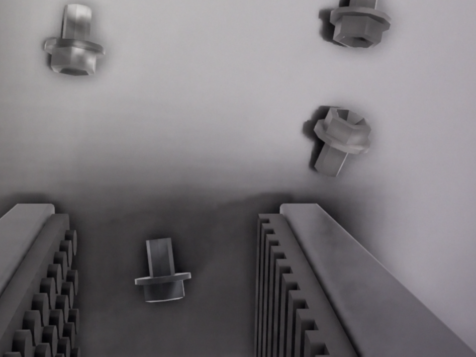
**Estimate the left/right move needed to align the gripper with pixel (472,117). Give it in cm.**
right by 4.1 centimetres

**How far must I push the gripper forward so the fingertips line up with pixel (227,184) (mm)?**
11 millimetres

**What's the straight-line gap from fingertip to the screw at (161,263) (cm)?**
0.7 centimetres

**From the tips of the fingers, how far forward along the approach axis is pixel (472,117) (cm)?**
1.2 centimetres

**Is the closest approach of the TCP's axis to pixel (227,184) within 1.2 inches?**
yep

